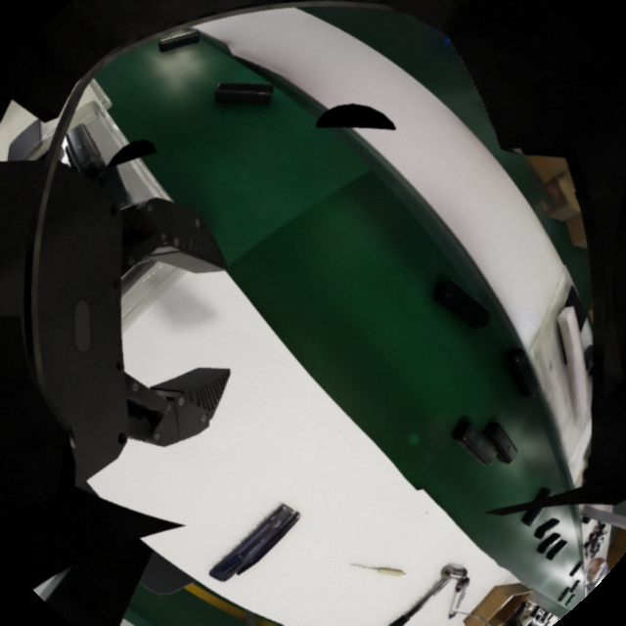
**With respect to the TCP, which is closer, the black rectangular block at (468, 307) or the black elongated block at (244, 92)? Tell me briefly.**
The black rectangular block.

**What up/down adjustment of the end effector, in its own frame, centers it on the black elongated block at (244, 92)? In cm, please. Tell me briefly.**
Go 35.7 centimeters up.

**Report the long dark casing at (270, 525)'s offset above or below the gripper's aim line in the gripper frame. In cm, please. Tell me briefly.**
24.9 centimeters down in the wrist view.

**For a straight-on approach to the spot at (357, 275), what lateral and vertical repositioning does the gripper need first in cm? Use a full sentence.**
Move the gripper 12.1 centimeters to the right and 5.5 centimeters up.

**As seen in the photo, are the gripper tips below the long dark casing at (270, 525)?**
No.

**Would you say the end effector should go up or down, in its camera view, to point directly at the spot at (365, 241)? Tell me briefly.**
Up, toward the spot at (365, 241).

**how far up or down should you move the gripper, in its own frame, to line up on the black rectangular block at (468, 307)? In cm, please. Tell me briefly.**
Move the gripper 1.4 centimeters up.

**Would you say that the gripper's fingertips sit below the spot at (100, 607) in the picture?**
No.

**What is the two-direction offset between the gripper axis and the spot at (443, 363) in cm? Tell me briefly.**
Just 25.0 centimeters to the right and 6.6 centimeters down.

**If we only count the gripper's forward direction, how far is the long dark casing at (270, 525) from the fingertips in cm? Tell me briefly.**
It's 5.6 centimeters.

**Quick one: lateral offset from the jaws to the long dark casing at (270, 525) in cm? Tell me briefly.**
That's 2.0 centimeters to the right.

